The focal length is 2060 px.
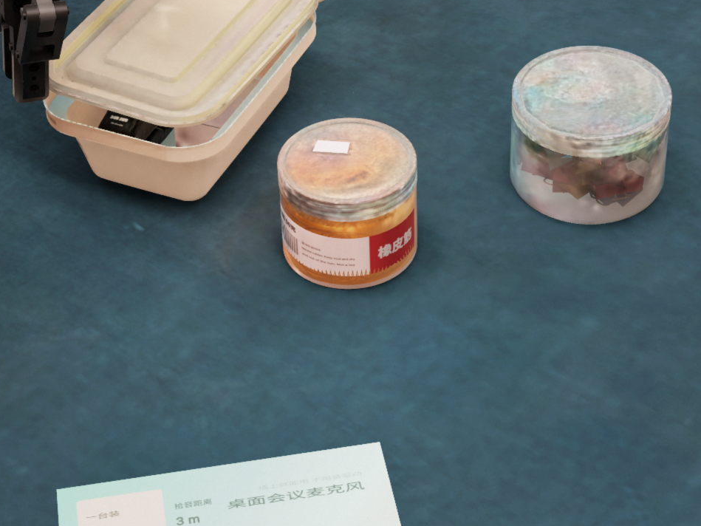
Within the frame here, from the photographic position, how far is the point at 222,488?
1.008 m

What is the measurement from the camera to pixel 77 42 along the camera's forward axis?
1.330m

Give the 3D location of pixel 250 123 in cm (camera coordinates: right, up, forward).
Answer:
(-6.6, 9.2, 135.8)

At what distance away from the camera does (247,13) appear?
135.1 centimetres

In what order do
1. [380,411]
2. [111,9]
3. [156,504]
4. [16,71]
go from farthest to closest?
[111,9] > [16,71] > [380,411] > [156,504]

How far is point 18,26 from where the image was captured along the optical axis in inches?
49.03

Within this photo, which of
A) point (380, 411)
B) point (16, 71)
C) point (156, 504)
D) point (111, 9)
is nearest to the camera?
point (156, 504)

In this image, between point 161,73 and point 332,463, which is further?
point 161,73

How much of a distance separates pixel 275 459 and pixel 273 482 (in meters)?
0.016

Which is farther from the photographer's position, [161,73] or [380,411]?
[161,73]

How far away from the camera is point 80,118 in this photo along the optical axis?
133.8cm

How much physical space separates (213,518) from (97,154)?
0.397 m

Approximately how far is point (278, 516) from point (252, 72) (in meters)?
0.398

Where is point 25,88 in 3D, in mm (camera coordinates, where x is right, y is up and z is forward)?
(-201, 108, 1275)

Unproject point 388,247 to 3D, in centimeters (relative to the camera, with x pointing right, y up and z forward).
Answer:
(2.3, 1.0, 124.9)

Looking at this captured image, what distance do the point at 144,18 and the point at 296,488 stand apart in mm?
445

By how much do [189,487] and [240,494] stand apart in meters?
0.026

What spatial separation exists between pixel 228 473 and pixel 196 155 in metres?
0.313

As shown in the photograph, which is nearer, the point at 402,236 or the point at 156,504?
the point at 156,504

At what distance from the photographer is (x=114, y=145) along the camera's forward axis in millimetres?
1288

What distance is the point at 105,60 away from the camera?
1.309 metres

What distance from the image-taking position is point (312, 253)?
1.250m

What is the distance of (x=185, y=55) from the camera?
131.0cm
